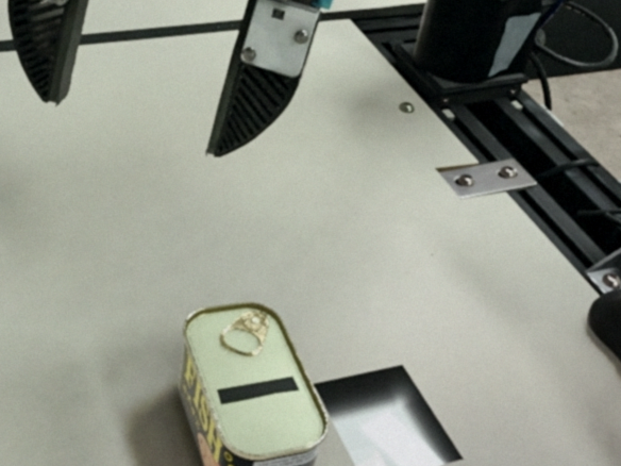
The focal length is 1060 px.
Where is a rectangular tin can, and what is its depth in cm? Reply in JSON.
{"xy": [249, 460], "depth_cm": 50.1}
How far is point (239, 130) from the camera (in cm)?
55.4
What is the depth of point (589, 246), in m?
0.759
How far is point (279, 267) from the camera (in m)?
0.685
